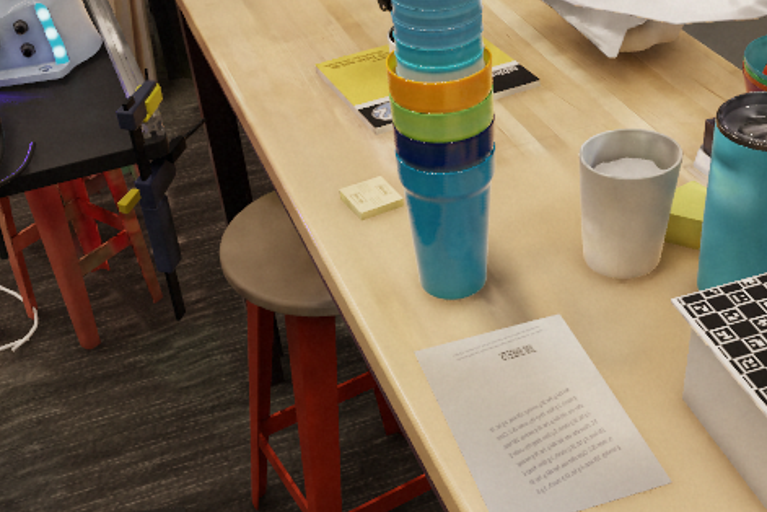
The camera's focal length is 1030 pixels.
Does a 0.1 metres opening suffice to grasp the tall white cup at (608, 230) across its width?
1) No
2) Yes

2) Yes

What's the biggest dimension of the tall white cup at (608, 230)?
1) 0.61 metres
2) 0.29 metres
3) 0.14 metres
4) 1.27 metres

3) 0.14 metres

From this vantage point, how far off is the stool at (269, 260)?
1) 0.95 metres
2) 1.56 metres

2) 1.56 metres

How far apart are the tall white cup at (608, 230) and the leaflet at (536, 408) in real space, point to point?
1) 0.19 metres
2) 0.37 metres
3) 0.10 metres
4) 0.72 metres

1) 0.19 metres

